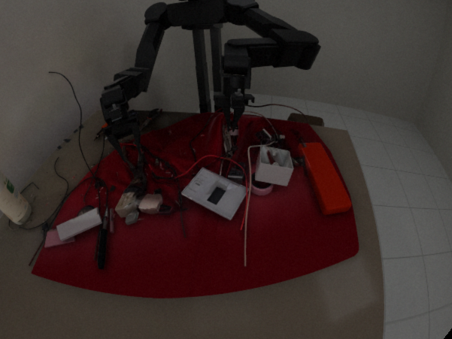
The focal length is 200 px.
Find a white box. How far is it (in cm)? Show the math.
Position in the image: (277, 177)
Opposite edges: (256, 162), (293, 169)
Size in pixels = √((293 − 256)² + (169 − 162)²) = 38 px
Physical size ≈ 8.6 cm
Depth = focal length × physical size ÷ size in pixels = 200 × 8.6 ÷ 38 = 45.3 cm
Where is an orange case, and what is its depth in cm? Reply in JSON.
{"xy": [334, 188], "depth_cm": 41.7}
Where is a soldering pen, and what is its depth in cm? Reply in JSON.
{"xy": [101, 241], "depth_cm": 36.3}
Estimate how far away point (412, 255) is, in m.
0.816
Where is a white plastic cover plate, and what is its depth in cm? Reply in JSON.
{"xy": [230, 204], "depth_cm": 42.4}
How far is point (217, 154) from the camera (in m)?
0.528
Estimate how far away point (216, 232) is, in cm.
39.5
